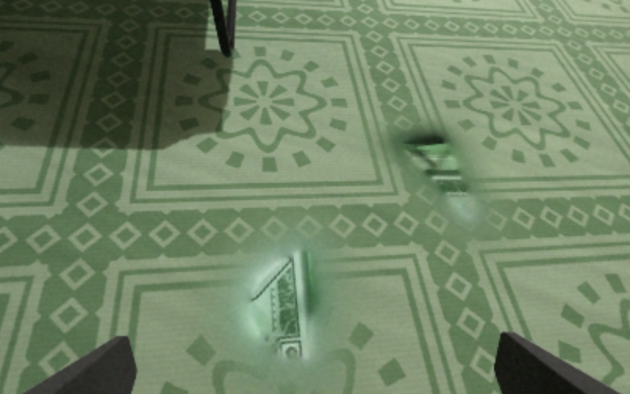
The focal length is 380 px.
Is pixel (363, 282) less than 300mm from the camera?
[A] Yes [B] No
[B]
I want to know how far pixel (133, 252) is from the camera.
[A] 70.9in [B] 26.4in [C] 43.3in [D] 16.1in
[D]
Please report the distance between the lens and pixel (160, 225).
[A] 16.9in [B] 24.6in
[A]
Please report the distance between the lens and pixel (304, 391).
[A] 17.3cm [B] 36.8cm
[B]
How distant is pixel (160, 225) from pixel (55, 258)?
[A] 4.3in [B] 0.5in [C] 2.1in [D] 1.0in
[A]
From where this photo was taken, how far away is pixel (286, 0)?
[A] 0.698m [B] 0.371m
[A]
